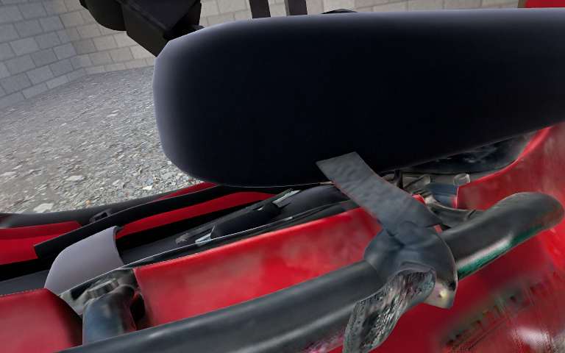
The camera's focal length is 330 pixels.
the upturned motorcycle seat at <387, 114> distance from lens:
0.182 m
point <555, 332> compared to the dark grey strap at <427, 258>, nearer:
The dark grey strap at <427, 258>
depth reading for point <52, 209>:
1.685 m
